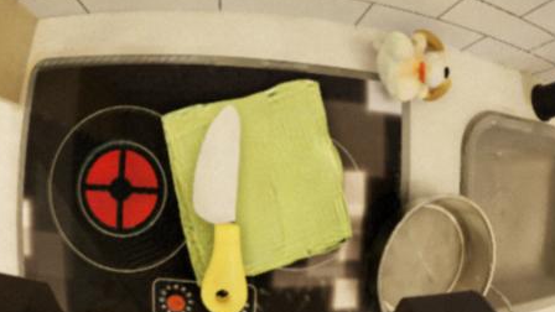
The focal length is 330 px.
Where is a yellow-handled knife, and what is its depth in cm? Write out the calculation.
Position in the image: (221, 134)
Edge pixels: (195, 212), (235, 210)
Size in pixels = sqrt((235 - 195)^2 + (212 - 210)^2) = 40 px
True size ≈ 2.3 cm
Depth = focal length * true size / size in pixels = 330 * 2.3 / 40 = 19.0 cm
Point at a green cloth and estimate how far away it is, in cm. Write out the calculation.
Position in the image: (281, 156)
Edge pixels: (238, 99), (279, 267)
Size in pixels = sqrt((279 - 238)^2 + (267 - 99)^2) = 173 px
True size ≈ 10.7 cm
Depth = focal length * true size / size in pixels = 330 * 10.7 / 173 = 20.4 cm
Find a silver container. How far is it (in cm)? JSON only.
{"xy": [409, 247], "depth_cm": 20.7}
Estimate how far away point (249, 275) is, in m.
0.199
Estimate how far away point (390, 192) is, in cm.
20.9
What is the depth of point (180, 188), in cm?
19.8
